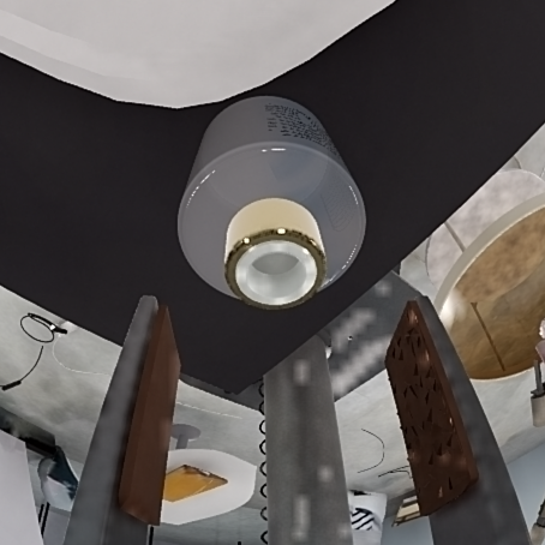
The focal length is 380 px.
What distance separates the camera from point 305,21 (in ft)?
0.435

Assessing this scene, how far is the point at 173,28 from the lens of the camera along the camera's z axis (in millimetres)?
140

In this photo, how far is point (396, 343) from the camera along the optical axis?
0.095m

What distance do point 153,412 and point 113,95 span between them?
14.3 centimetres

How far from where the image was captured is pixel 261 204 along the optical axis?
115mm

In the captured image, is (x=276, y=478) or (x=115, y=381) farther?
(x=276, y=478)

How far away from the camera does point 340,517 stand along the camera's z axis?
54.8 cm

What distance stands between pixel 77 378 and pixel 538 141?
2151mm

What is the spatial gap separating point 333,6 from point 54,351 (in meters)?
1.753

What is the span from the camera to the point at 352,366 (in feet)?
3.276

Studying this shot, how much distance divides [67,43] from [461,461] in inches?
8.15

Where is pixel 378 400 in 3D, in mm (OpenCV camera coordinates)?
(555, 657, 1818)

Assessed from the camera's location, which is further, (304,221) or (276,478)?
(276,478)

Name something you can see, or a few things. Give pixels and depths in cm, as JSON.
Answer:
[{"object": "translucent blue-grey bottle", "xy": [271, 160], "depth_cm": 11.0}]

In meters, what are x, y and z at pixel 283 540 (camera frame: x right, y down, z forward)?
(0.025, 0.450, 0.520)

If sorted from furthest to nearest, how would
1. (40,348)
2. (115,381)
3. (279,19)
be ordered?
(40,348) > (279,19) > (115,381)

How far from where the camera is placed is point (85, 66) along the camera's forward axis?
0.137 meters

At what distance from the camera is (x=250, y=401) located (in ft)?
3.575
